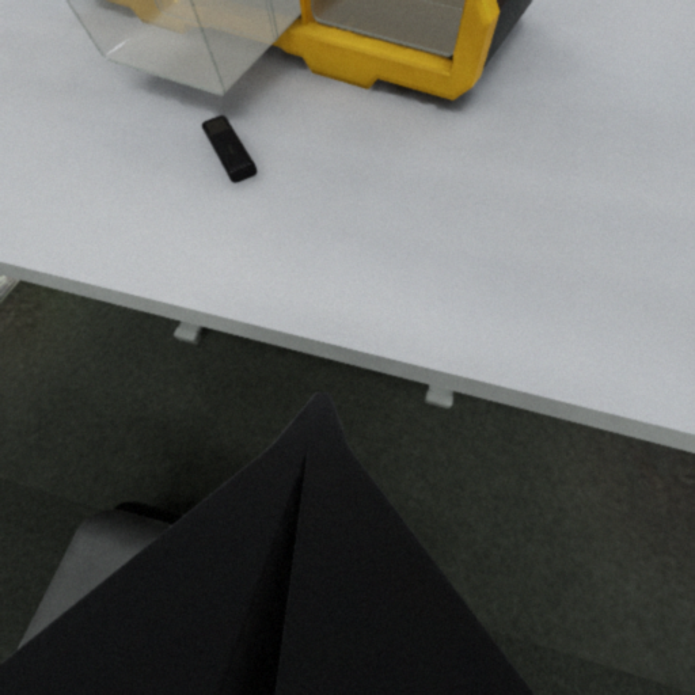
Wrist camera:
Tell me if point 344,249 is beyond 8 centimetres from the camera.
Yes
Need depth of the black usb flash drive at pixel 243,170 from the camera. Tell me briefly.
From the lens, the black usb flash drive at pixel 243,170 is about 20 centimetres away.
How far away does point 333,192 sit from the point where this was shot? Tell me briefly.
Point 333,192 appears at a camera distance of 20 centimetres.
I need to know which of point 196,304 and point 109,444 is farther from the camera. Tell me briefly.
Between point 109,444 and point 196,304, the one that lies farther from the camera is point 109,444.
Which is further off, point 508,213 or point 668,121? Tell me briefly.
Depth comparison of point 508,213 and point 668,121: the farther is point 668,121.
